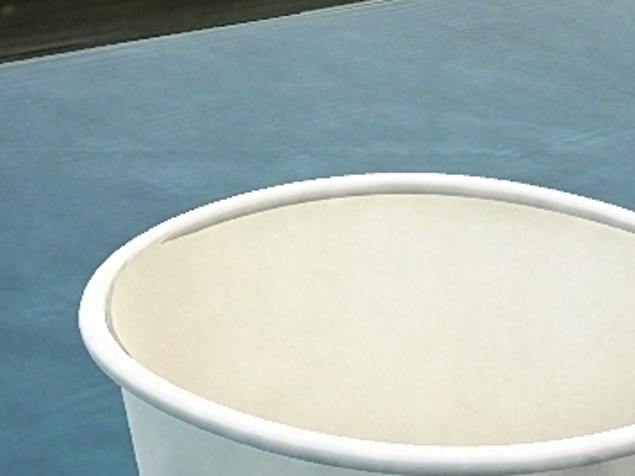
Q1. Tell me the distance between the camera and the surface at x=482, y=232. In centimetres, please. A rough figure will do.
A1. 21

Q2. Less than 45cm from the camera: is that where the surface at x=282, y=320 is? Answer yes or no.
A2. Yes

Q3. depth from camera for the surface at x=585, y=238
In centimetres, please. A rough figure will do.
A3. 20

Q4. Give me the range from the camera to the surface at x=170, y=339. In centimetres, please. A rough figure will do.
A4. 19

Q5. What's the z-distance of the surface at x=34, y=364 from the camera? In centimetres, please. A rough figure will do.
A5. 35

